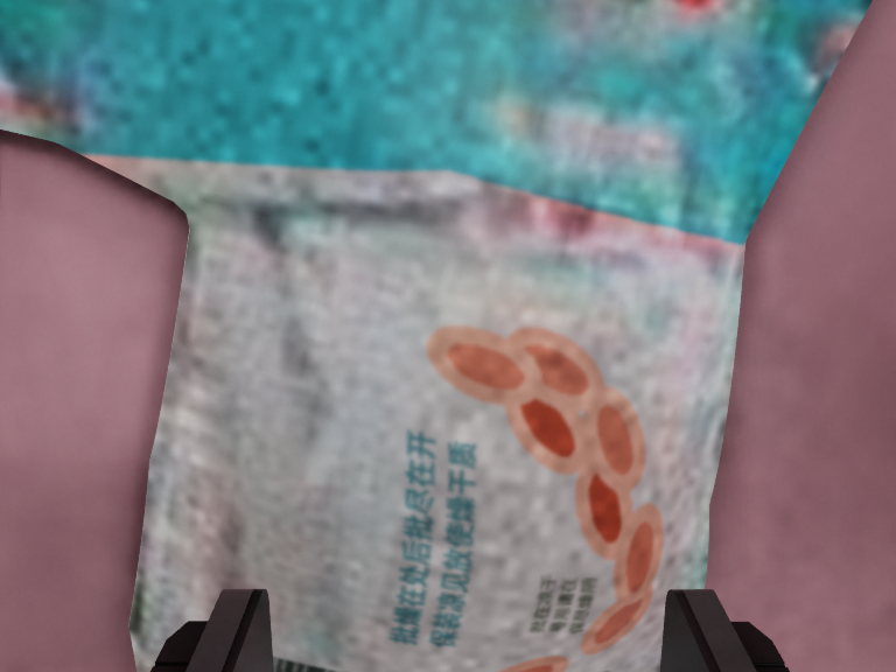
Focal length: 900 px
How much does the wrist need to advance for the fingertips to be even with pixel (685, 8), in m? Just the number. 0.051
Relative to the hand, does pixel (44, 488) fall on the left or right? left
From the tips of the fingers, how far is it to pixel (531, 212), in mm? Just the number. 79
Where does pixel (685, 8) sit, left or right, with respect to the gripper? right
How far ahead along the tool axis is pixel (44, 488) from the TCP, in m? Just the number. 0.062
